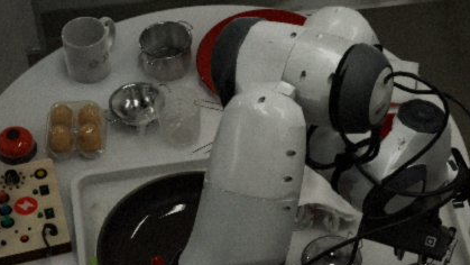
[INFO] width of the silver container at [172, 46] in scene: 0.1 m
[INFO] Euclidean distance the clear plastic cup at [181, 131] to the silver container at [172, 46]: 0.3 m
